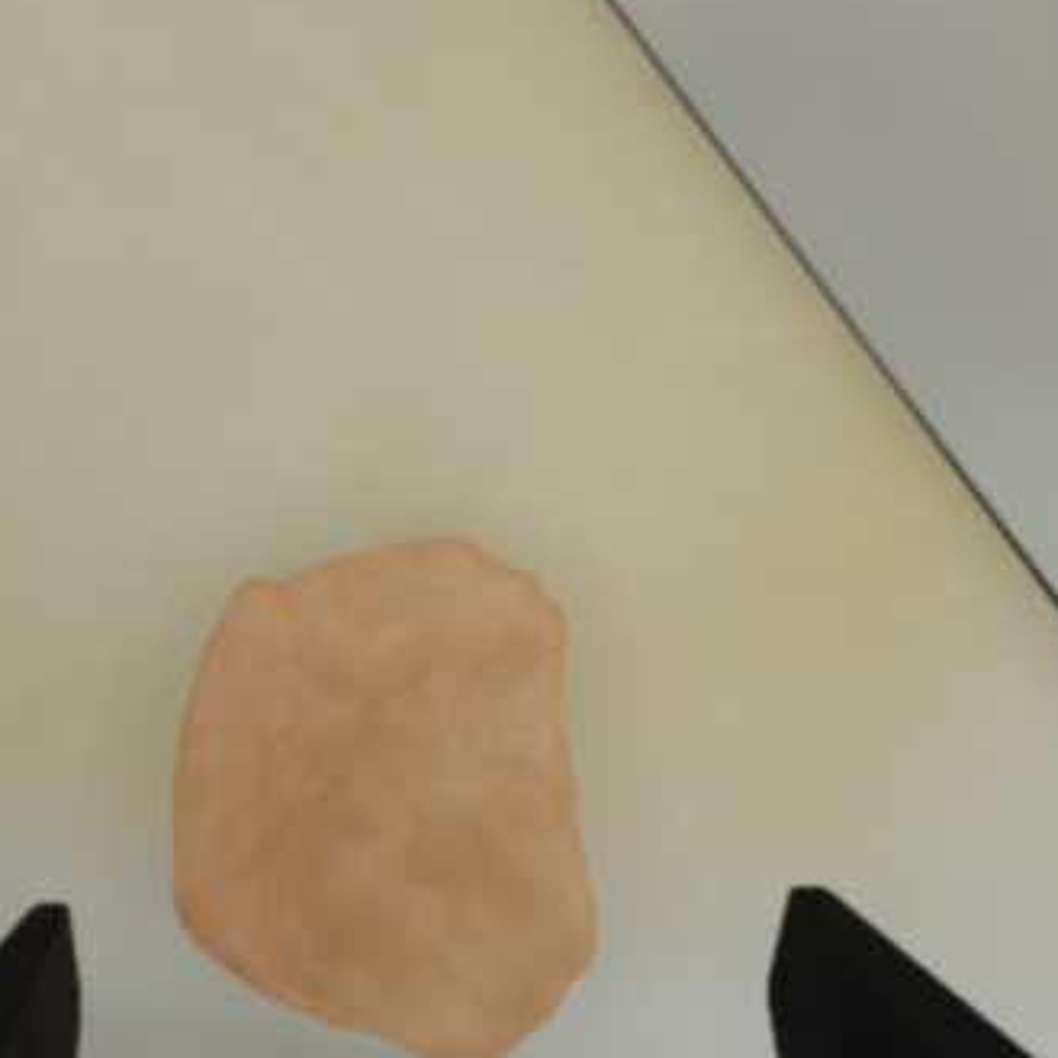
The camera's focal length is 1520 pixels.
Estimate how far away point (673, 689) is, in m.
0.16
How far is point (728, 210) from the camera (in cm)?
15.4
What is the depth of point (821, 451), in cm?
15.6
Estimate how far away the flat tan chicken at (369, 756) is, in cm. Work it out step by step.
True size ≈ 4.8 cm
Edge pixels: (348, 553), (399, 1047)
Apparent size = √((399 - 348)² + (1047 - 553)²) = 497 px
Depth = focal length · true size / apparent size = 1520 · 4.8 / 497 = 14.7 cm
